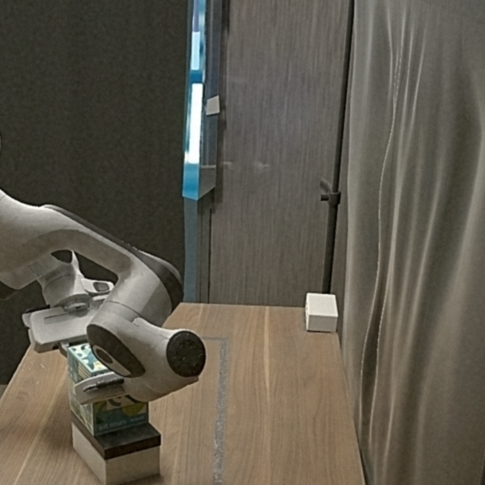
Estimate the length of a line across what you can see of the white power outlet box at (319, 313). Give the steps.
Actual span ≈ 8.0 cm
Edges: (305, 313), (337, 313)
Apparent span = 337 - 305 = 32 px
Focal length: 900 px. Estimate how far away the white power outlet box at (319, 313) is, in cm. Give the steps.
Depth = focal length · actual span / apparent span = 900 · 8.0 / 32 = 225.0 cm
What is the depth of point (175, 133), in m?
3.294
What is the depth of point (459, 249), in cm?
106.1
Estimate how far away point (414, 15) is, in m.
1.306
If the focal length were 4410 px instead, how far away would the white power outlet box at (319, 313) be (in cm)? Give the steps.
Depth = focal length · actual span / apparent span = 4410 · 8.0 / 32 = 1102.5 cm
